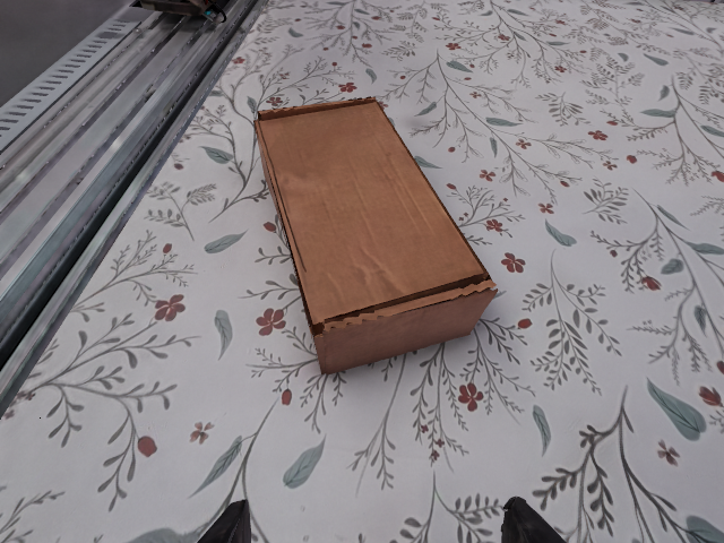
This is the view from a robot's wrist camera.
Along the viewing direction, how far away is the spot at (490, 404)? Write numbers in words. -> twenty-one centimetres
I'm wondering how far the spot at (485, 407) is from the spot at (703, 482). Write numbers in words. -> eleven centimetres
From where this photo was taken, how far away is the spot at (485, 407)? Write numbers in words. -> twenty-one centimetres
Depth of the brown cardboard box at (372, 223) from the viewer? Write numbers in words. -> twenty-two centimetres
Estimate depth: the spot at (160, 354). Write numbers in words. -> twenty-two centimetres
depth from camera for the spot at (172, 212)
Write numbers in words. -> twenty-eight centimetres
Measure the brown cardboard box at (372, 223) to the spot at (172, 212), straight line. Write numbers in words. -> sixteen centimetres
If I'm looking through this camera, how far away is the spot at (364, 523)? Write numbers in words. -> eighteen centimetres
